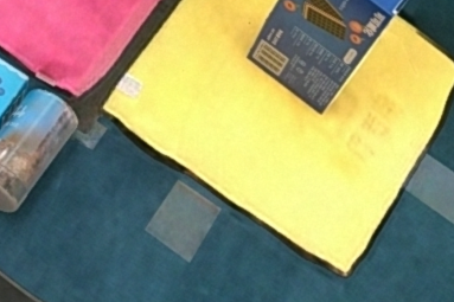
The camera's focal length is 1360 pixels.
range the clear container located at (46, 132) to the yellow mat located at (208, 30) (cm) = 23
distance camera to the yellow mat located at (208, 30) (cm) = 142
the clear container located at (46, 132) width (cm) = 6
